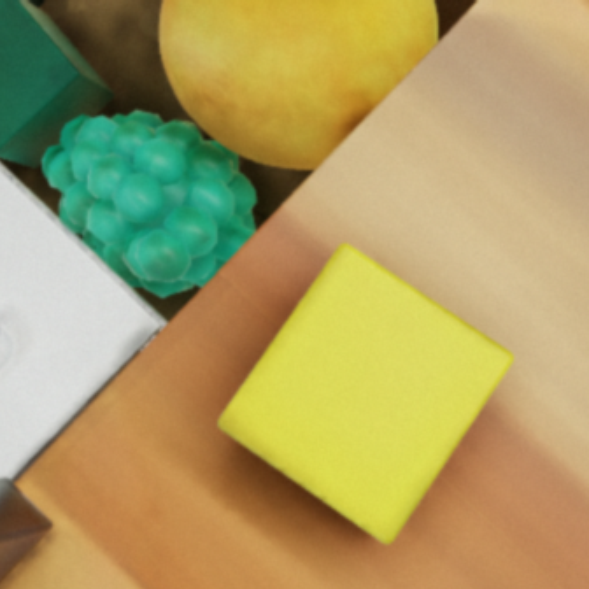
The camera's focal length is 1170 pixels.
| width (the yellow cube near (x=340, y=369)) | 28 mm |
| camera range to the yellow cube near (x=340, y=369) | 159 mm |
